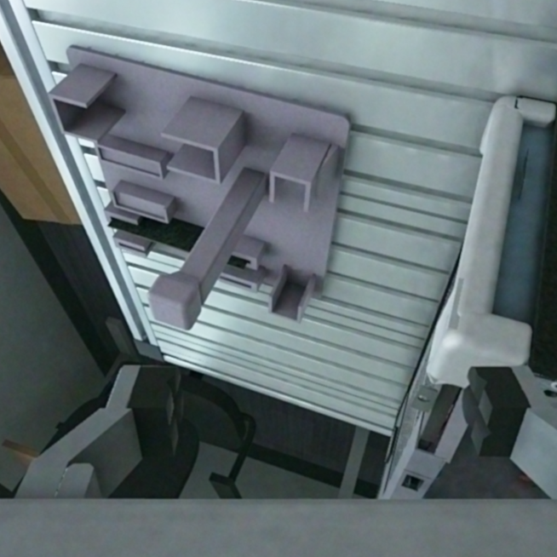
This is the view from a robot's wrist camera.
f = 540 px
- In the actual world, the parts holder tray at (247, 192) is how far from the point at (404, 41), in centimetres?
- Roughly 15.2 cm.
- Would the parts holder tray at (247, 192) be more than 50 cm from the camera in this shot?
- no
- Find the distance between the point at (507, 12) and the point at (152, 269). (Unit: centimetres)
- That's roughly 44.5 cm.
